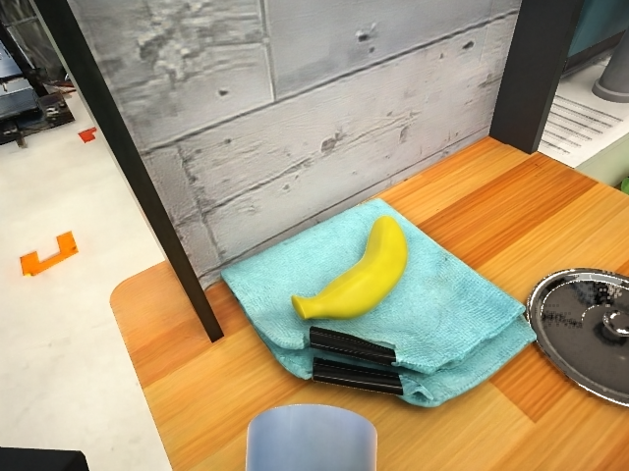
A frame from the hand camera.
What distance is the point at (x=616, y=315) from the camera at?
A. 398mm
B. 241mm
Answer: B
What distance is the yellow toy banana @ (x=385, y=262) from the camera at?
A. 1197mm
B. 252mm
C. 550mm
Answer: B
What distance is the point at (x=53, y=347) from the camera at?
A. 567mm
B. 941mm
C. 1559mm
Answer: B
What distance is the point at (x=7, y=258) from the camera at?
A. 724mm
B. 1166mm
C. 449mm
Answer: B
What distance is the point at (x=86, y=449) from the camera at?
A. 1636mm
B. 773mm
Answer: B
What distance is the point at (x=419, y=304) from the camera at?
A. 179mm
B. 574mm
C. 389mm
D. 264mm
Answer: D
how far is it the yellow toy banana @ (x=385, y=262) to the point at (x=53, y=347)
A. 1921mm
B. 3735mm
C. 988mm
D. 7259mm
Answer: C
